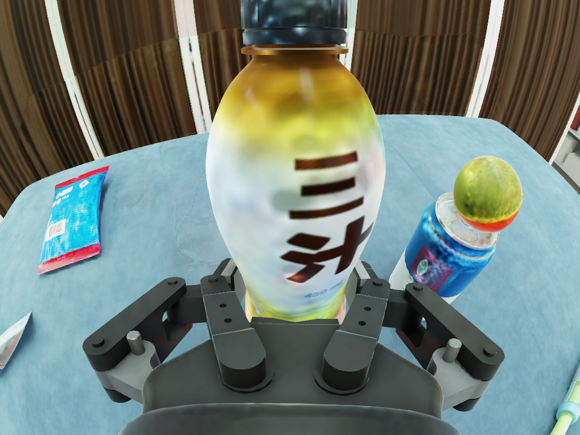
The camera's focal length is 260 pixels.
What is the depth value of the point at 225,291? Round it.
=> about 10 cm
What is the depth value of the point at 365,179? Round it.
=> about 7 cm
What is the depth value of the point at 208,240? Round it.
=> about 28 cm
